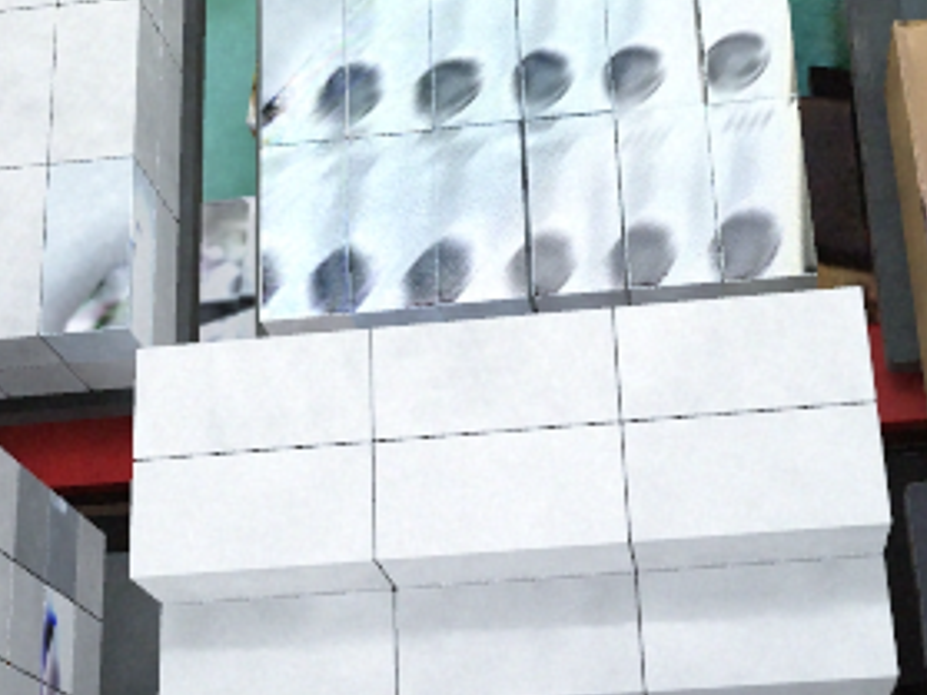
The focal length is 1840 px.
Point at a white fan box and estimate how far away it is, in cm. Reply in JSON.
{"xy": [752, 21], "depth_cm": 138.3}
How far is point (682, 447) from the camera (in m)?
1.002
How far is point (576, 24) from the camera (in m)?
1.398
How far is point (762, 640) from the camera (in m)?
1.019
